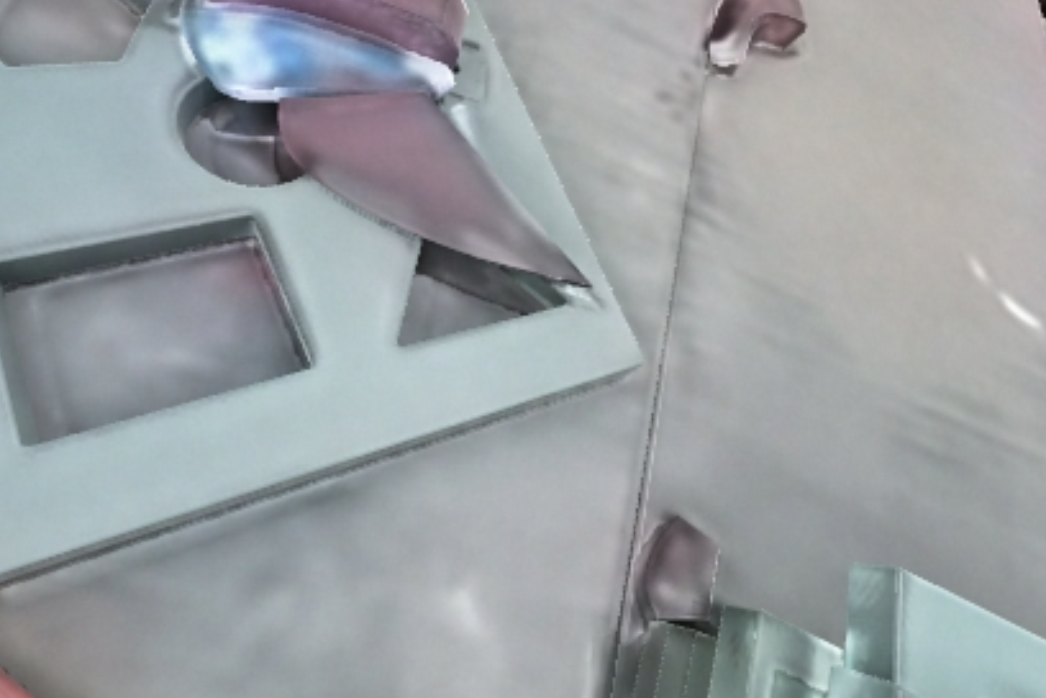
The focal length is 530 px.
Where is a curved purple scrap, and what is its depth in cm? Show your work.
Position in the image: (247, 42)
Opposite edges: (179, 17), (469, 17)
Span in pixels = 469 - 179 = 290 px
True span ≈ 5.7 cm
Distance from the camera = focal length * true span / span in pixels = 530 * 5.7 / 290 = 10.4 cm
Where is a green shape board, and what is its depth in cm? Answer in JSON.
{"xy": [93, 152], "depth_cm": 9.3}
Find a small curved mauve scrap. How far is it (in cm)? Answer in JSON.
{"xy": [755, 1], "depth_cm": 16.2}
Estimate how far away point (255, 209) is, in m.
0.099
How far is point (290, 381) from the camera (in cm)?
9.1
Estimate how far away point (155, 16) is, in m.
0.104
